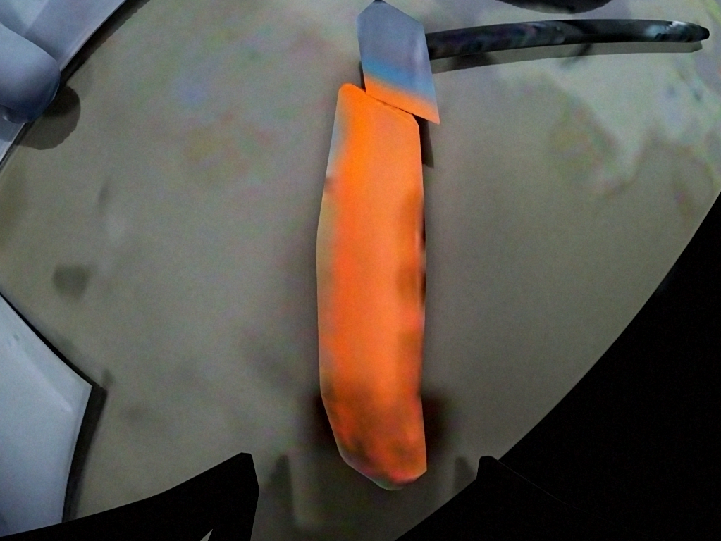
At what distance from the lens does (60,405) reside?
0.413ft

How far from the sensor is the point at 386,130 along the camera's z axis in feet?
0.34

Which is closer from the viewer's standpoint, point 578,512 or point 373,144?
point 578,512

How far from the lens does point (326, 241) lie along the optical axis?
4.40 inches

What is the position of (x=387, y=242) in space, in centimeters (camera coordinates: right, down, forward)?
(0.7, -0.8, 11.1)

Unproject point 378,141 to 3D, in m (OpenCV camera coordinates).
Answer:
(0.005, -0.035, 0.105)

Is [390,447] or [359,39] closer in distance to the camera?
[359,39]

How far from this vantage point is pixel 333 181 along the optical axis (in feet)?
0.36

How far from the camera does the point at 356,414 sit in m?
0.12

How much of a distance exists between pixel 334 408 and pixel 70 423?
113 mm

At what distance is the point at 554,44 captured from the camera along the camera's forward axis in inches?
4.35

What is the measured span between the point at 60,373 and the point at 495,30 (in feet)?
0.65

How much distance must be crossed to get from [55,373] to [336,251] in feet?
0.41

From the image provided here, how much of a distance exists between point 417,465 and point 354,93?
11.9 cm

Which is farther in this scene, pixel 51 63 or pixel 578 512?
pixel 51 63

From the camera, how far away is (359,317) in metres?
0.11

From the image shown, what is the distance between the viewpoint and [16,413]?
12.7cm
